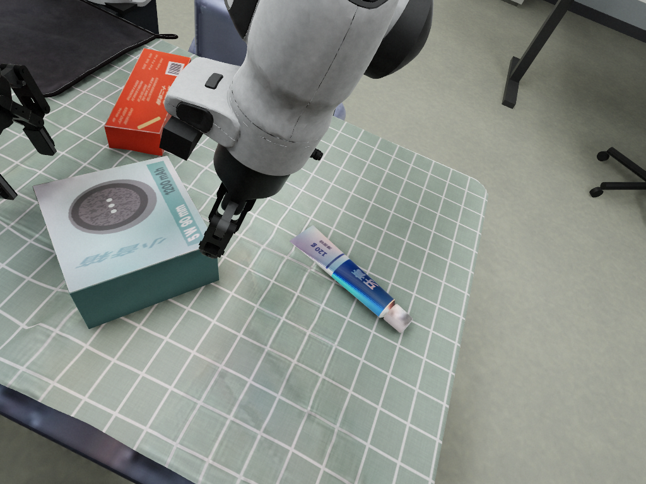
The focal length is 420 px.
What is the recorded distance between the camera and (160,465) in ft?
1.479

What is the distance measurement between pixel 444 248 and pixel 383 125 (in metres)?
1.514

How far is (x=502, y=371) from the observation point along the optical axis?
144.7 centimetres

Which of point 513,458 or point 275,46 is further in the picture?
point 513,458

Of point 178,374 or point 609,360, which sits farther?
point 609,360

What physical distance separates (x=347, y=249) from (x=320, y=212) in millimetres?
83

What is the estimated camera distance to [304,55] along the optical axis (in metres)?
0.271

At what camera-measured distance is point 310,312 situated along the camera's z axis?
59.5 centimetres

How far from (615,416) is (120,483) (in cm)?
156.5

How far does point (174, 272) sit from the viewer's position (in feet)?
1.701

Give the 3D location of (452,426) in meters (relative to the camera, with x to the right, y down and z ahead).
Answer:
(0.402, 0.574, 1.295)

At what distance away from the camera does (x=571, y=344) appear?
1580 mm

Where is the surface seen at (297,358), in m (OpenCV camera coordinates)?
(-0.034, 0.155, 0.552)

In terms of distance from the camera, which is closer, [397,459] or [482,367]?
[397,459]

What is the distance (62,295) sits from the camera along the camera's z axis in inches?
20.94

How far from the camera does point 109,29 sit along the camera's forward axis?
85.7 cm

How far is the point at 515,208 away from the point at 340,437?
174.8 centimetres

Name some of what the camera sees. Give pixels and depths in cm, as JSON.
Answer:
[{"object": "teal product box", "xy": [99, 247], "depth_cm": 47.9}]
